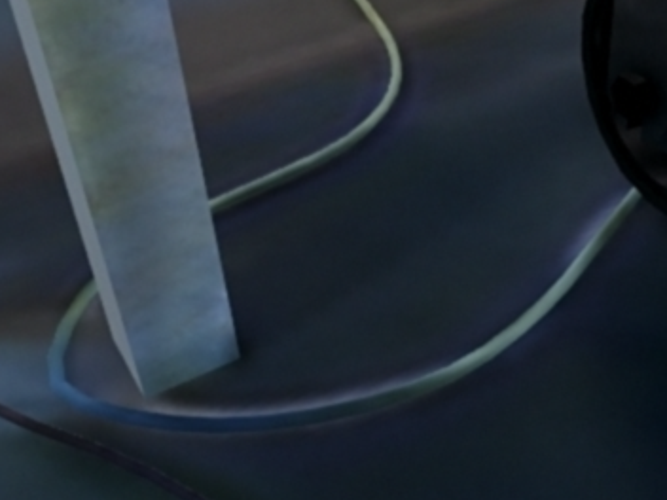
How far off is the power cord near (624, 209) from whoever took this picture?
48.6 centimetres
Which one's further back, the spot at (324, 160) or the spot at (639, 120)?
The spot at (324, 160)
Depth of the spot at (364, 127) from the viewer?
57.0 centimetres
How far does the spot at (652, 125) lie from the point of view of this shot?
41.4 centimetres
Estimate the camera's range to the spot at (192, 430).
40.2 centimetres
Work out how far the spot at (61, 336) is from the camera's viewpoint.
44.9 centimetres
Determine the distance from the spot at (639, 120) to the spot at (652, 125).
2.0 centimetres
Depth reading at the spot at (662, 114)?
40.5 centimetres
